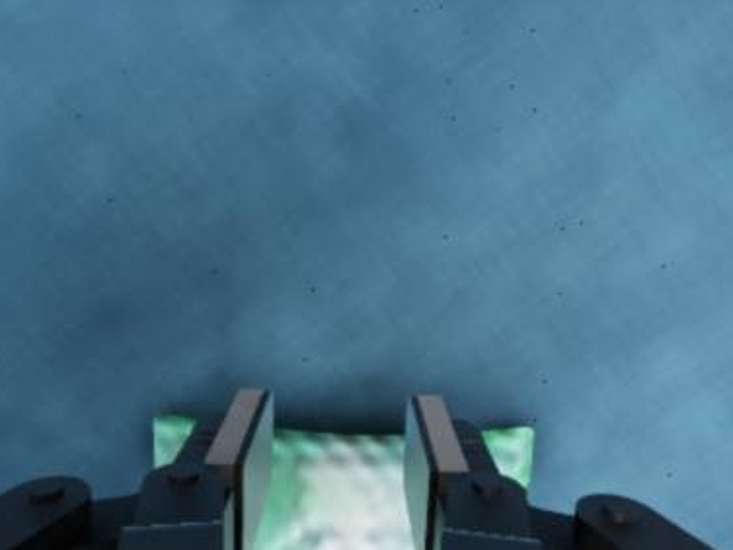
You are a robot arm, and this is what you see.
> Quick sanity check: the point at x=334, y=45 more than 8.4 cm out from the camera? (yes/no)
Yes
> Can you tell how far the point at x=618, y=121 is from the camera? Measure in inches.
6.5 in
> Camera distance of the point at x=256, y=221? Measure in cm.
17.1 cm
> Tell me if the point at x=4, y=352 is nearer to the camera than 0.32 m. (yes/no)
Yes
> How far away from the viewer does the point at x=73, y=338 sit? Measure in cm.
17.9 cm
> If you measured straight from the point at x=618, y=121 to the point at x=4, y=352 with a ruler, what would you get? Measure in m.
0.159 m
